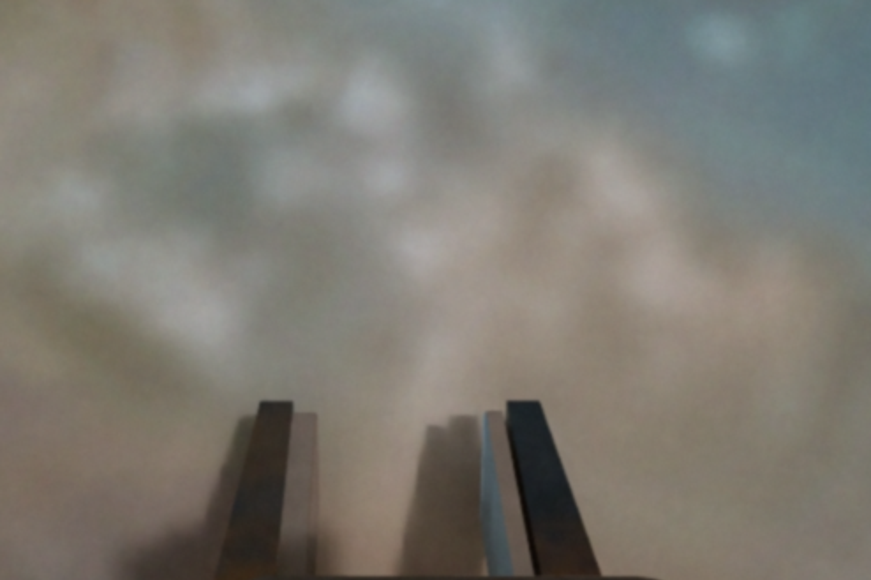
image from the wrist: is it up or down to get on the spot at pixel (73, 78)
[A] down
[B] up
[B] up
Camera view: the spot at pixel (73, 78) left or right of the gripper?
[A] right
[B] left
[B] left
Forward gap along the tool axis between gripper tips and the spot at pixel (73, 78)?
[A] 0.11 m
[B] 0.05 m
[B] 0.05 m
